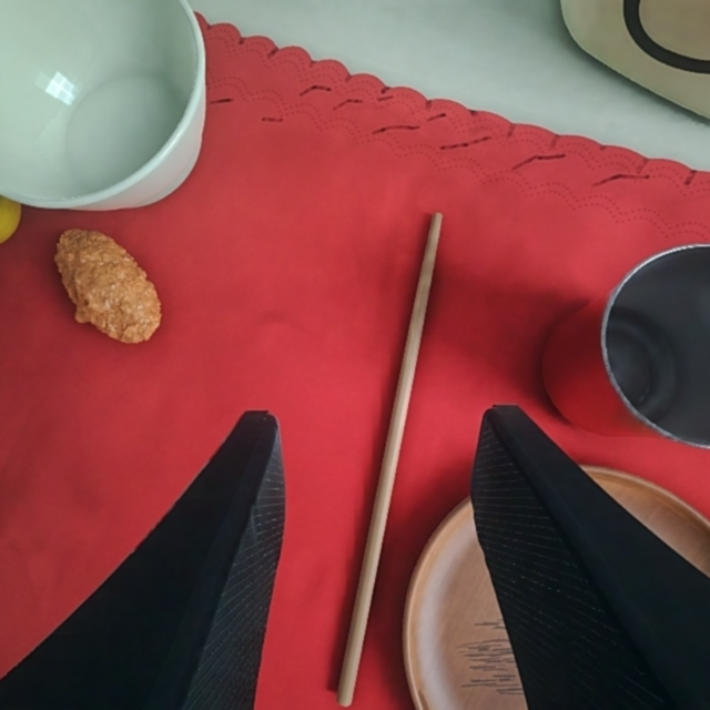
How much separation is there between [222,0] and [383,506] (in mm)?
307

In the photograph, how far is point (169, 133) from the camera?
26.8cm

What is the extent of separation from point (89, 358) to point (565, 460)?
26.1cm

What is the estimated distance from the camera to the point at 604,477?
0.214 meters

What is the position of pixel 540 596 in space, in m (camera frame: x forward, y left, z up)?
(0.062, -0.024, -0.031)

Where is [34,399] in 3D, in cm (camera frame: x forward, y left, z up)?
(26.2, 17.4, -2.4)

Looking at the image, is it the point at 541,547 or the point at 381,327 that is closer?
the point at 541,547

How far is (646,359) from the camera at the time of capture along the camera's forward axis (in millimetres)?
230

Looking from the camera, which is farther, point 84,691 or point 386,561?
point 386,561

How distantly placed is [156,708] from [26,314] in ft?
0.957

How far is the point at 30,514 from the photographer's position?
254 mm

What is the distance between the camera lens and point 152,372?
25.8cm

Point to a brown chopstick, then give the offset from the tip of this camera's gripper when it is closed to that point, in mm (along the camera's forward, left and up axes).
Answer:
[404, 399], offset (147, -19, -4)

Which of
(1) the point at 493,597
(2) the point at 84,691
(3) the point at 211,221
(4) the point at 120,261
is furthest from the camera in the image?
(3) the point at 211,221

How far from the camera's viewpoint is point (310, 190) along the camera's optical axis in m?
0.263

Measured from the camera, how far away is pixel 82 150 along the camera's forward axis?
0.272 meters

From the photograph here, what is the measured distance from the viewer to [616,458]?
0.748 feet

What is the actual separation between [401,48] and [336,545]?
27.3 cm
